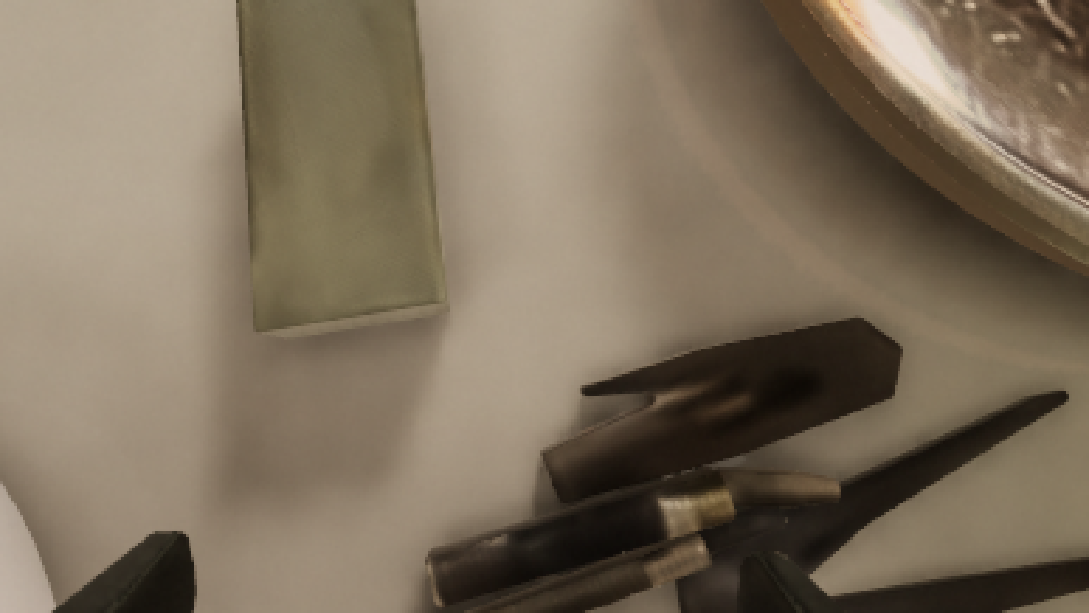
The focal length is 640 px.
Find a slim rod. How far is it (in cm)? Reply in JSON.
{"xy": [538, 605], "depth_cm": 16.9}
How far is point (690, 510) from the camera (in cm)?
17.1
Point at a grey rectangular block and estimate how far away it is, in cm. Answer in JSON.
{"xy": [355, 156], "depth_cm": 17.8}
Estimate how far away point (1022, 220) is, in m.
0.160
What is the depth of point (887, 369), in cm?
18.2
